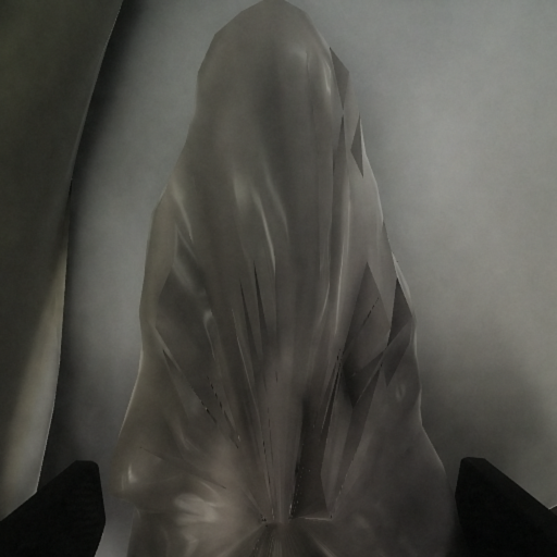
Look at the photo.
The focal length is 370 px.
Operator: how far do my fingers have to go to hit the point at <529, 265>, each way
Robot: Right 7.6cm / up 5.2cm / forward 3.1cm
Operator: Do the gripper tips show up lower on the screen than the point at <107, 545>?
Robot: No
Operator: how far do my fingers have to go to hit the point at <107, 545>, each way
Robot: Left 6.0cm / down 4.5cm / forward 2.0cm
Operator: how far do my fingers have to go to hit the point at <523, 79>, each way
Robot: Right 7.0cm / up 10.5cm / forward 3.8cm
